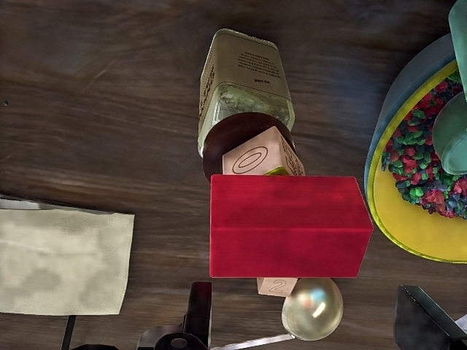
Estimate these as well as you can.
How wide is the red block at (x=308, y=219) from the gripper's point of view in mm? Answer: about 40 millimetres
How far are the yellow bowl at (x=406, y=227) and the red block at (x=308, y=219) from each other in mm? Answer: about 180 millimetres
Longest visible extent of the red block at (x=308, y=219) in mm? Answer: about 58 millimetres
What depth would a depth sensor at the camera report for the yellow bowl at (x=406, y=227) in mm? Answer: about 317 millimetres
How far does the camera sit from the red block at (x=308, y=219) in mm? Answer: about 165 millimetres
